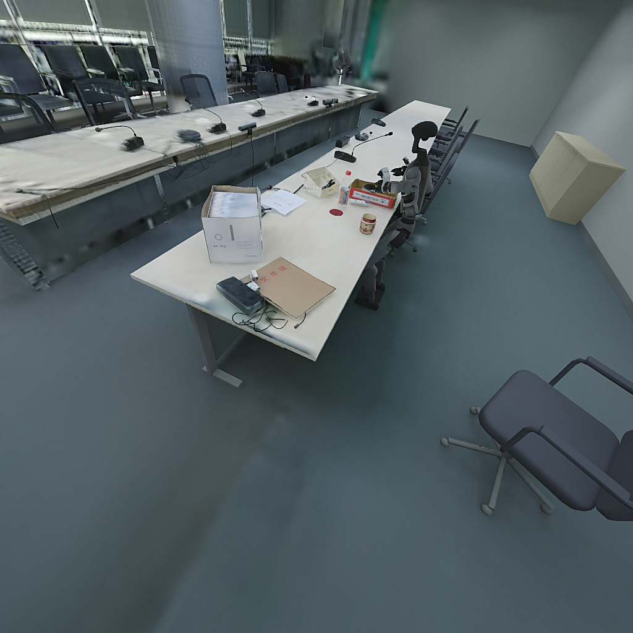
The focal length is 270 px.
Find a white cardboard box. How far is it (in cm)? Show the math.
Location: (230, 245)
Opposite edges: (202, 225), (261, 223)
Span in the image = √((261 - 202)² + (225 - 223)²) = 59 px
True span ≈ 23.4 cm
Distance from the camera = focal length · true span / span in the image = 270 · 23.4 / 59 = 107.1 cm
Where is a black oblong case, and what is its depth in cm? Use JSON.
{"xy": [246, 293], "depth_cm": 103.9}
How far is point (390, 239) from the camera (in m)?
1.77
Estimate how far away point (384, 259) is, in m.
2.24
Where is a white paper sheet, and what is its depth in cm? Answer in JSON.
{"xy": [288, 203], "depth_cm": 170.2}
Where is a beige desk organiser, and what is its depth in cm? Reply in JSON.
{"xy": [313, 177], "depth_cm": 189.9}
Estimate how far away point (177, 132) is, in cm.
228.6
